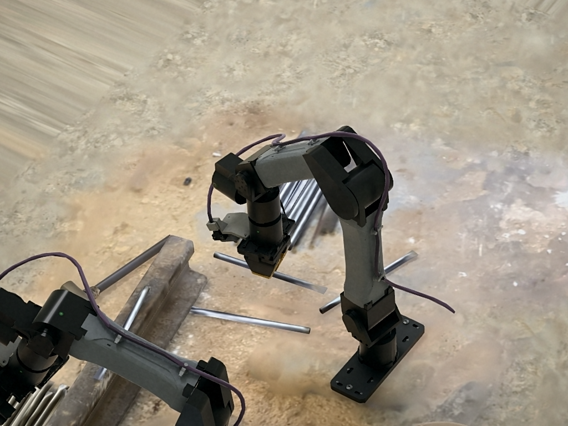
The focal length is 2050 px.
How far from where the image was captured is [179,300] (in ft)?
11.775

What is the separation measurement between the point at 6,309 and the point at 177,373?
260mm

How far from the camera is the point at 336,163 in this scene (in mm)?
3206

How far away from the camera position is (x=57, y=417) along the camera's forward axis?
331.2 centimetres

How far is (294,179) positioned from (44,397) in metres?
0.569

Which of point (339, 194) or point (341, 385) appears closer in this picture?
point (339, 194)

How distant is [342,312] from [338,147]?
31.3 cm

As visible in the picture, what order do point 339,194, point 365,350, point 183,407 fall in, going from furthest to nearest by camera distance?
point 365,350 > point 339,194 > point 183,407

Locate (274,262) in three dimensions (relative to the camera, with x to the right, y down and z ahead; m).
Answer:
(-0.017, 0.085, 3.510)

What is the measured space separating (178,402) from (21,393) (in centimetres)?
26.7

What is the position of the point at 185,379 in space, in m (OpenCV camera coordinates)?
(-0.137, 0.231, 2.843)

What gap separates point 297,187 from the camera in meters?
3.785

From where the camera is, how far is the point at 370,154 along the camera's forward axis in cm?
323.0

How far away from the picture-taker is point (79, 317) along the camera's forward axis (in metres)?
2.853

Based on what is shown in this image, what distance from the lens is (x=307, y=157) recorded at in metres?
3.211

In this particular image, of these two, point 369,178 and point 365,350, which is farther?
point 365,350

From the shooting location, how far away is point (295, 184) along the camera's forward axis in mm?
3792
